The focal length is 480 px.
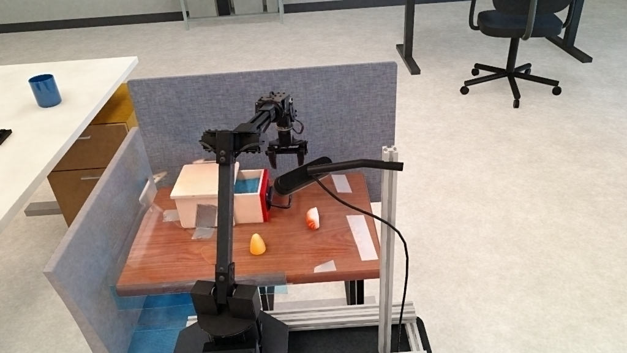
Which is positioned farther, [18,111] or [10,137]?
[18,111]

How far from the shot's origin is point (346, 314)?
902 mm

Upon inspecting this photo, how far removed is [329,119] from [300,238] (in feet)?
1.09

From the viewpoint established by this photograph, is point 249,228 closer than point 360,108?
Yes

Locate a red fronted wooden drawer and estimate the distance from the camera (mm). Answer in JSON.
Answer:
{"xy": [251, 202], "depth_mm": 1144}

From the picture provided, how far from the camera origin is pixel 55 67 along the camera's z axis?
6.702 feet

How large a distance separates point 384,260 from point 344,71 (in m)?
0.60

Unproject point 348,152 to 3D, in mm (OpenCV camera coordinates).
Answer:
(94, -66, 1312)

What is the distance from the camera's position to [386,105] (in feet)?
4.07

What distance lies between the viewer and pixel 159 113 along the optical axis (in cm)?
123.2

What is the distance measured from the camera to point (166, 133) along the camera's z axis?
1.26m

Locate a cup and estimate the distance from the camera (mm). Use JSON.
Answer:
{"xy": [47, 85], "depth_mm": 1636}

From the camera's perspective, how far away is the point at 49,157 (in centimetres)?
136.5

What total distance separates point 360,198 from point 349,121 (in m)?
0.20

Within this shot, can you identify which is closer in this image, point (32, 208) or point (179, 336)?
point (179, 336)

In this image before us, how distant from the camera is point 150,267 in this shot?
1.06m

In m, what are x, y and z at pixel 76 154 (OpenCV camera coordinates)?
(-0.970, -0.089, 1.967)

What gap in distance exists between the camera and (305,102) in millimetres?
1228

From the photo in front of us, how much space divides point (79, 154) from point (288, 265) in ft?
4.33
